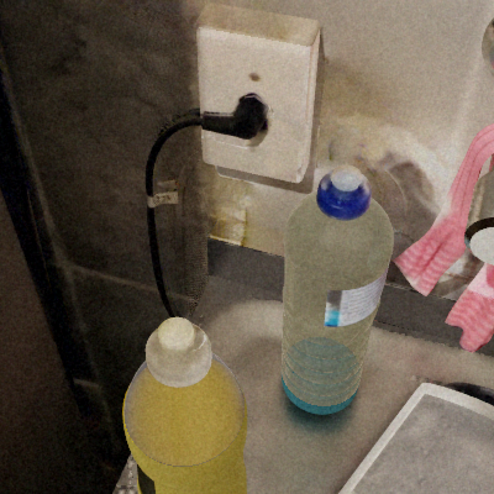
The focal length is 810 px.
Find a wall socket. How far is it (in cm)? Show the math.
Location: (268, 105)
Endpoints: (198, 87), (314, 97)
Span in pixels = √((314 - 198)² + (97 - 87)²) = 116 px
Physical span ≈ 7.4 cm
Distance = focal length · physical span / span in pixels = 810 · 7.4 / 116 = 51.7 cm
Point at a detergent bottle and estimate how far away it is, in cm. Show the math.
Location: (332, 324)
Endpoints: (282, 297), (377, 310)
Span in pixels = √((377 - 282)² + (310 - 297)²) = 96 px
Physical span ≈ 5.7 cm
Distance = focal length · physical span / span in pixels = 810 · 5.7 / 96 = 48.1 cm
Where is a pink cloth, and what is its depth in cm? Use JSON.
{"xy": [453, 221], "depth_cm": 43.8}
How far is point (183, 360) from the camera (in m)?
0.335
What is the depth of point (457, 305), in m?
0.482
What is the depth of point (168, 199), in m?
0.582
